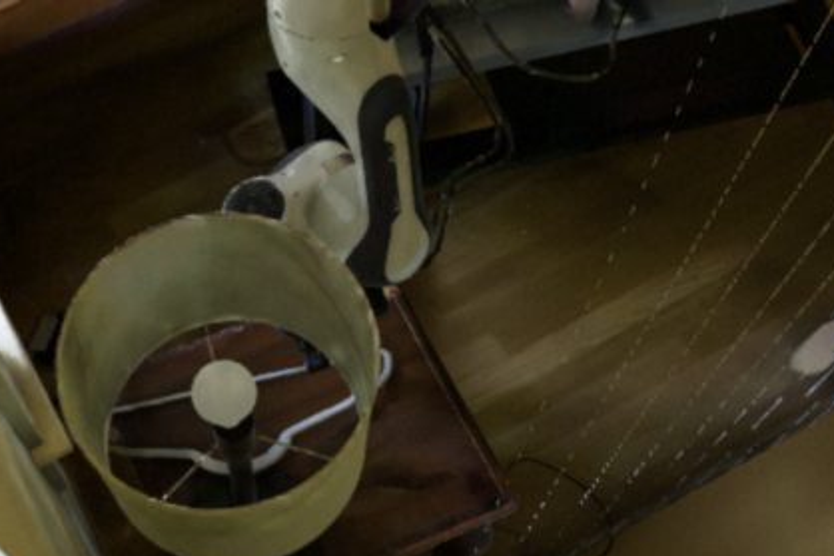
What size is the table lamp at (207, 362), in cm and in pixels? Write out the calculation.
Actual size: about 31.5 cm
Endpoints: (104, 259), (347, 502)
Apparent size = sqrt((347 - 104)^2 + (502 - 259)^2) = 344 px
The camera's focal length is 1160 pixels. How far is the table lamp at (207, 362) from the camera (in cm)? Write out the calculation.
Distance from the camera = focal length * actual size / apparent size = 1160 * 31.5 / 344 = 106.2 cm
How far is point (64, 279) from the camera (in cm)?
216.8
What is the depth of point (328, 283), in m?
1.07
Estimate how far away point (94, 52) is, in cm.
238.0
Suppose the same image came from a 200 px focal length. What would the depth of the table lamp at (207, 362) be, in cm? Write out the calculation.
Distance from the camera = focal length * actual size / apparent size = 200 * 31.5 / 344 = 18.3 cm
